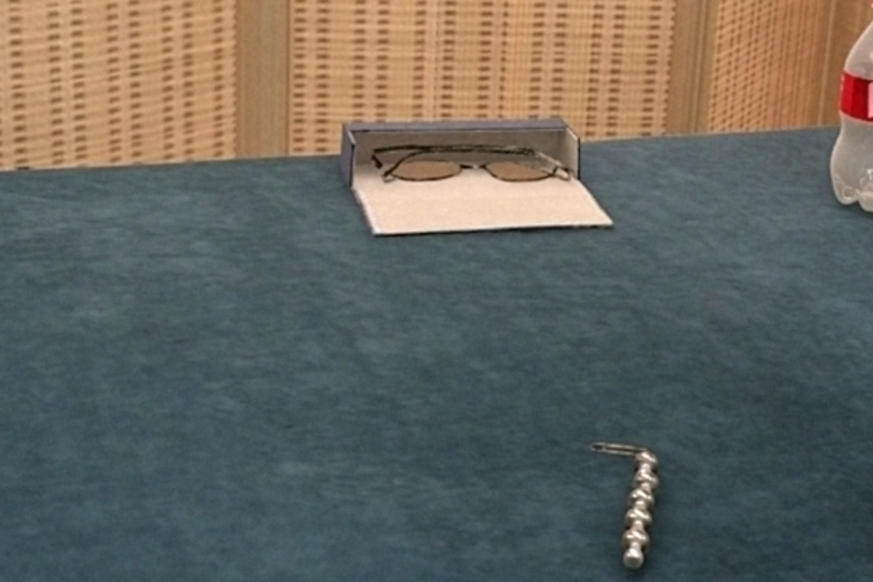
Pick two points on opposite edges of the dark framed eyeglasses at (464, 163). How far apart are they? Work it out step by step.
Physical size ≈ 13.0 cm
Endpoints: (374, 164), (558, 162)
Apparent size = √((558 − 374)² + (164 − 162)²) = 184 px
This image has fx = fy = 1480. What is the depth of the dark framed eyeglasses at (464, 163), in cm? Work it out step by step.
Depth = focal length × physical size / apparent size = 1480 × 13.0 / 184 = 104.6 cm
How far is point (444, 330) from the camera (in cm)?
80.0
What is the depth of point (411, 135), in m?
1.058
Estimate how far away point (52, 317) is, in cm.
79.0
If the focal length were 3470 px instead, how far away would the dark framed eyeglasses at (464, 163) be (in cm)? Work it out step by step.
Depth = focal length × physical size / apparent size = 3470 × 13.0 / 184 = 245.2 cm
